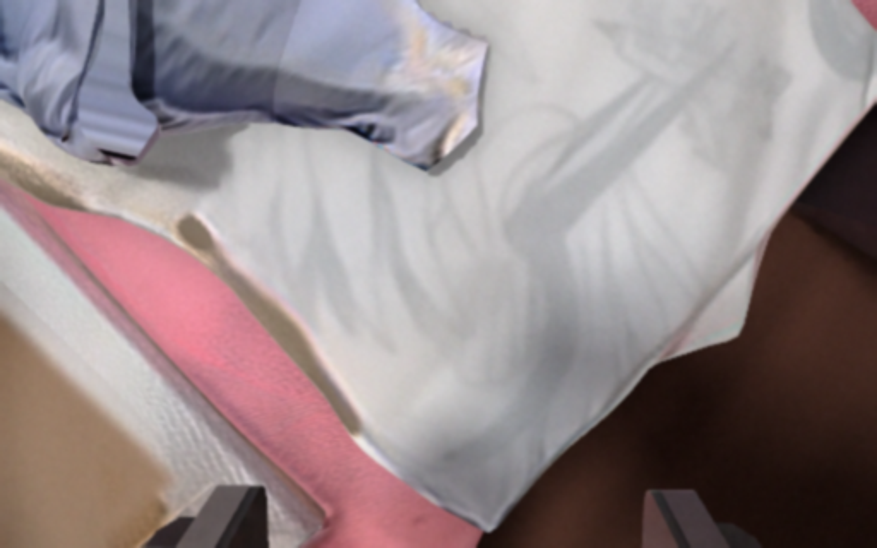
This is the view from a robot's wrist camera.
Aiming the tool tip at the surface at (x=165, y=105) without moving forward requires 8.2 cm to the left and 6.6 cm up.
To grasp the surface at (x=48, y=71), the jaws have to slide left.
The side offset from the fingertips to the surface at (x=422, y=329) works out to 1.2 cm to the left.
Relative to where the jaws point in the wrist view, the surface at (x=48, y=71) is 7.5 cm up.
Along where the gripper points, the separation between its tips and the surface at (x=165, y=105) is 13.8 cm.
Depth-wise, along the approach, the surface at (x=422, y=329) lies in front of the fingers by 16.4 cm.
